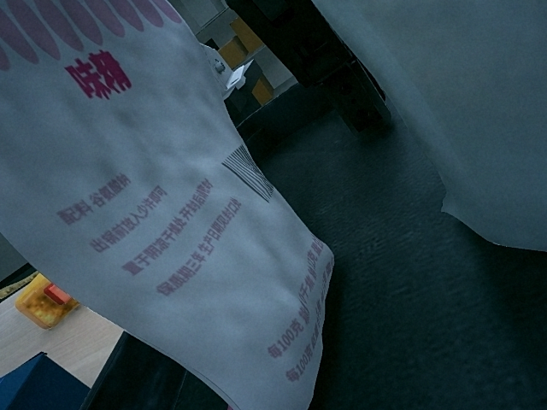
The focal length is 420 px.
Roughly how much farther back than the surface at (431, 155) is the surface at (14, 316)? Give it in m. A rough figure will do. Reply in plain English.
Estimated 0.36 m.
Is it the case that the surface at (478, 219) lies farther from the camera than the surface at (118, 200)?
yes
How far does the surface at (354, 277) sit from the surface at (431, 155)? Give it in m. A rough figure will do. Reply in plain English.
0.06 m or so.
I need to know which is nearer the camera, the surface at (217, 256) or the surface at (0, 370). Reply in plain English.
Should be the surface at (217, 256).
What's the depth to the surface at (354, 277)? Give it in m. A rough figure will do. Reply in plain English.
Somewhere near 0.15 m.
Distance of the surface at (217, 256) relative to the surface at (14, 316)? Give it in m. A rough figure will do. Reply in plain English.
They're about 0.46 m apart.
